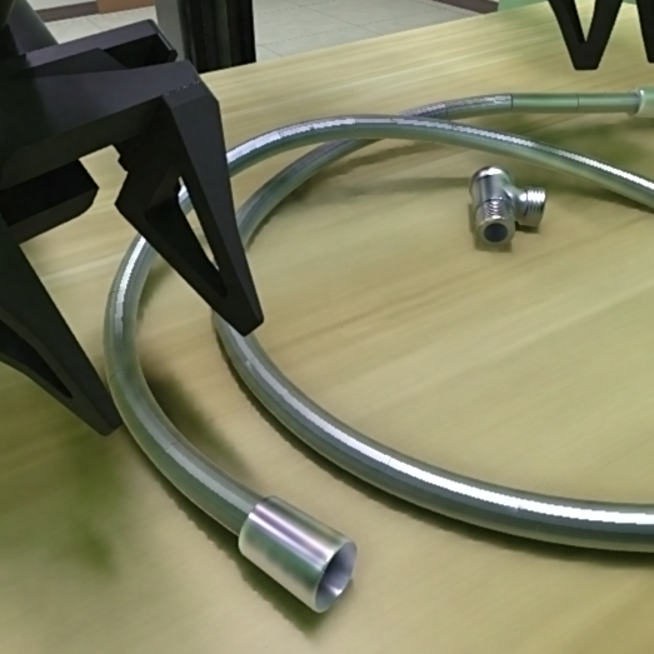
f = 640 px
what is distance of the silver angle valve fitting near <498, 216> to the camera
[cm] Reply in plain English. The depth of the silver angle valve fitting near <498, 216> is 35.4 cm.
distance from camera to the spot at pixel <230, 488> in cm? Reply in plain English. The distance between the lens and the spot at pixel <230, 488> is 22.0 cm.
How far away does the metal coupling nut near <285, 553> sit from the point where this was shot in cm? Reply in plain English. From where the picture was taken, the metal coupling nut near <285, 553> is about 20.0 cm away.
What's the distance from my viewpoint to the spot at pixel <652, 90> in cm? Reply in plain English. The picture puts the spot at pixel <652, 90> at a depth of 47.8 cm.
